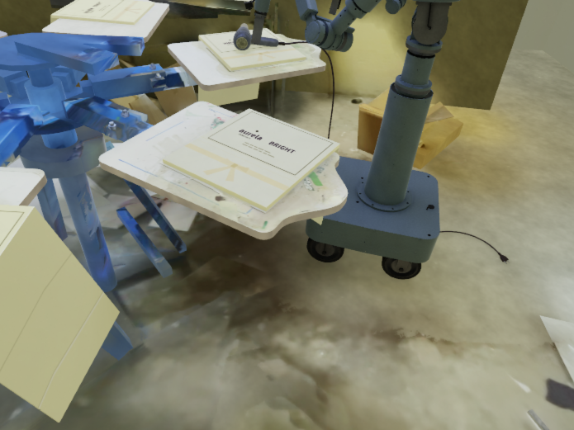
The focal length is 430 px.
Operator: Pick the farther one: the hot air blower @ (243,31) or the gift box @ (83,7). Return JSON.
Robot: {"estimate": "gift box"}
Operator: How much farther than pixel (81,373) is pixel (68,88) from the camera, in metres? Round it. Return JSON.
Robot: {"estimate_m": 0.5}
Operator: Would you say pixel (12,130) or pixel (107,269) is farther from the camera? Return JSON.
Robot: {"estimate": "pixel (107,269)"}
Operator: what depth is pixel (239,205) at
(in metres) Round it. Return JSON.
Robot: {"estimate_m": 0.9}
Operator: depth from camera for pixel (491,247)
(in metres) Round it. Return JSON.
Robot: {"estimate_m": 2.2}
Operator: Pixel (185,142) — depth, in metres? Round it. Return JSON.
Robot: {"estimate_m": 1.1}
